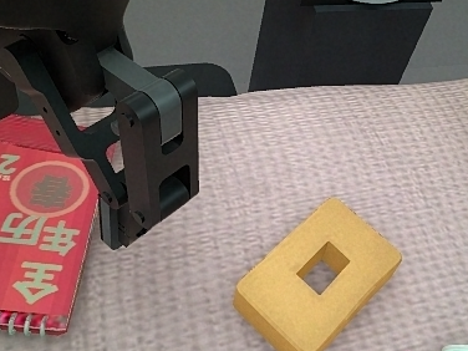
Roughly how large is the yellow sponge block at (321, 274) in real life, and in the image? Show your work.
Actual size ≈ 11.6 cm
Edge pixels: (261, 335), (370, 226)
Size in pixels = √((370 - 261)² + (335 - 226)²) = 154 px
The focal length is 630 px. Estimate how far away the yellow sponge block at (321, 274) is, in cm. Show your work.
Depth = focal length · actual size / size in pixels = 630 · 11.6 / 154 = 47.5 cm
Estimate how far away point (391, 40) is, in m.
0.73
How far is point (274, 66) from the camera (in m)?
0.81
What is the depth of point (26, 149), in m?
0.47
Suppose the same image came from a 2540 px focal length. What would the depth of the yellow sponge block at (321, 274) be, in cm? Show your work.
Depth = focal length · actual size / size in pixels = 2540 · 11.6 / 154 = 191.3 cm
